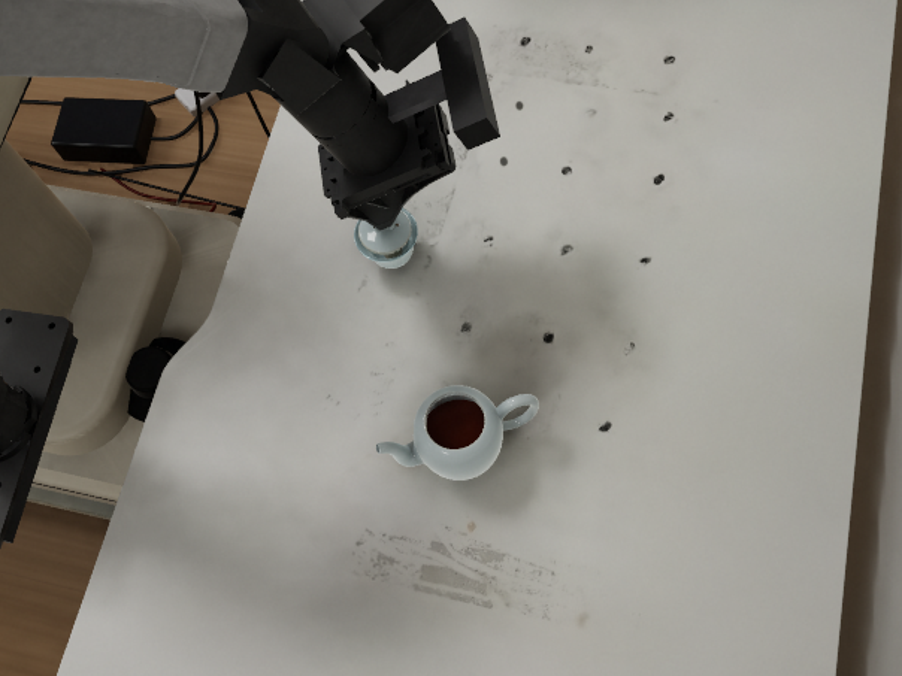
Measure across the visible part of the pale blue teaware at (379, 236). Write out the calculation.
Physical span ≈ 4.4 cm
Opposite edges: (361, 241), (410, 228)
Span in pixels = sqrt((410 - 361)^2 + (241 - 228)^2) = 51 px
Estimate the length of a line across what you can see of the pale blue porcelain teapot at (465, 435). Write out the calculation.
Physical span ≈ 7.3 cm
Opposite edges: (429, 395), (492, 464)
Span in pixels = sqrt((492 - 429)^2 + (464 - 395)^2) = 93 px
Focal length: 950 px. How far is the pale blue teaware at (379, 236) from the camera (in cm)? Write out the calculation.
Distance from the camera = focal length * physical span / span in pixels = 950 * 4.4 / 51 = 82.0 cm
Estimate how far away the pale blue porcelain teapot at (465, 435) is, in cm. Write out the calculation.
Distance from the camera = focal length * physical span / span in pixels = 950 * 7.3 / 93 = 74.6 cm
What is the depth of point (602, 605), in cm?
74.8
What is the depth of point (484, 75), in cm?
67.6
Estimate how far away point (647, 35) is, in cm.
93.2
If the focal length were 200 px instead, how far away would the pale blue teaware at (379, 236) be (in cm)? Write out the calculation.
Distance from the camera = focal length * physical span / span in pixels = 200 * 4.4 / 51 = 17.3 cm
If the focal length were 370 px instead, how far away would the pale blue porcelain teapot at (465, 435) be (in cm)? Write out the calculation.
Distance from the camera = focal length * physical span / span in pixels = 370 * 7.3 / 93 = 29.0 cm
